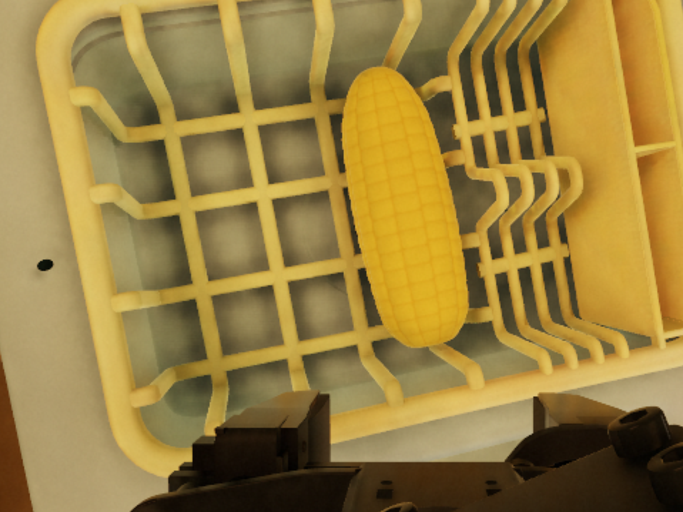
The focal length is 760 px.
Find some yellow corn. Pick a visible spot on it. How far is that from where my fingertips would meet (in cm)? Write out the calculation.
Where the fingertips would meet: at (431, 434), depth: about 18.9 cm
Yellow corn: at (387, 171), depth: about 23.2 cm
Ahead = object depth - fingertip depth = 23.2 - 18.9 = 4.3 cm
Right of the fingertips: about -1.3 cm
Down from the fingertips: about -7.3 cm
Total distance = sqrt(ahead^2 + right^2 + down^2) = sqrt(4.3^2 + (-1.3)^2 + (-7.3)^2) = 8.6 cm
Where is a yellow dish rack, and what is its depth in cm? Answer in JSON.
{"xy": [642, 111], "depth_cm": 23.9}
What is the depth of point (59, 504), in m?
0.20
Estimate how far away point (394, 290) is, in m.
0.24
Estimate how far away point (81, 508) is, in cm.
20.4
